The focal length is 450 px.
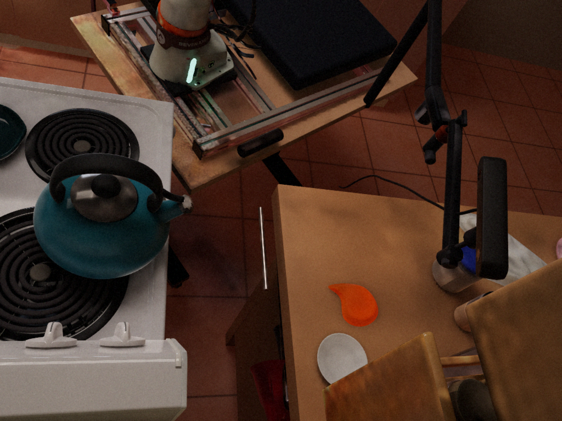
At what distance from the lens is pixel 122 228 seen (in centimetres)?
66.5

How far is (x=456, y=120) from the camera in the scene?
762 mm

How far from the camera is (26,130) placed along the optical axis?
79.4 cm

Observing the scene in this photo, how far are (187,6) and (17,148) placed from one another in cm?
46.4

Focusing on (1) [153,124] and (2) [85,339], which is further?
(1) [153,124]

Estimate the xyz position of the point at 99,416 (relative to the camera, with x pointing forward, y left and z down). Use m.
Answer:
(0.441, 0.178, 0.203)

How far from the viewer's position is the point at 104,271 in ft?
2.188

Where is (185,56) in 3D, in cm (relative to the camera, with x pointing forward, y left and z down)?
(108.1, 23.0, -37.3)

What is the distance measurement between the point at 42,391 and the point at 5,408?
30mm

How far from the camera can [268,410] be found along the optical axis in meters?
0.804

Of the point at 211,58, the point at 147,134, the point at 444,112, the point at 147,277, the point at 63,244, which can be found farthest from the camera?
the point at 211,58

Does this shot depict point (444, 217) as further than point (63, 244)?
Yes

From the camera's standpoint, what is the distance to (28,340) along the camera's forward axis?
1.550 ft

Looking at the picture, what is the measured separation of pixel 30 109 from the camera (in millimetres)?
842

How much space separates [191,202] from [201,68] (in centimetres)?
55.1

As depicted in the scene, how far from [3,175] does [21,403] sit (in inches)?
19.23

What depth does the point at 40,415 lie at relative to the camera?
1.330 ft

